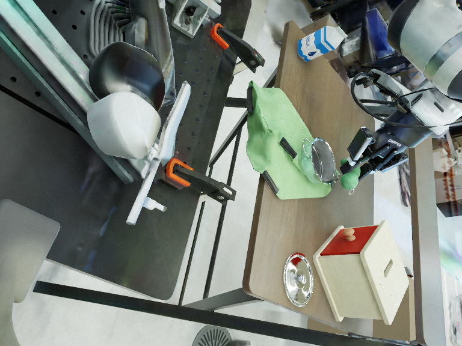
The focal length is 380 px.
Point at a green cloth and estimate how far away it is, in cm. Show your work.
Location: (266, 128)
Endpoints: (248, 83), (305, 198)
Apparent size = √((305 - 248)² + (198 - 83)²) = 128 px
Physical size ≈ 26.6 cm
Distance = focal length · physical size / apparent size = 380 · 26.6 / 128 = 79.0 cm
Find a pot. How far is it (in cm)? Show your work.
Location: (313, 168)
Endpoints: (313, 140), (322, 182)
Apparent size = √((322 - 313)² + (182 - 140)²) = 43 px
Physical size ≈ 8.8 cm
Distance = focal length · physical size / apparent size = 380 · 8.8 / 43 = 77.8 cm
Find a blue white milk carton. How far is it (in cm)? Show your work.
Location: (322, 36)
Endpoints: (297, 53), (343, 31)
Apparent size = √((343 - 297)² + (53 - 31)²) = 51 px
Physical size ≈ 10.7 cm
Distance = focal length · physical size / apparent size = 380 · 10.7 / 51 = 79.7 cm
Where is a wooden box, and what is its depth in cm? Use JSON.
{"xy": [357, 289], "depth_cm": 71.4}
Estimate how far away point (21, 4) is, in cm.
35.8
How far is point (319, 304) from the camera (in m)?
0.734
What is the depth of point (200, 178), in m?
0.502
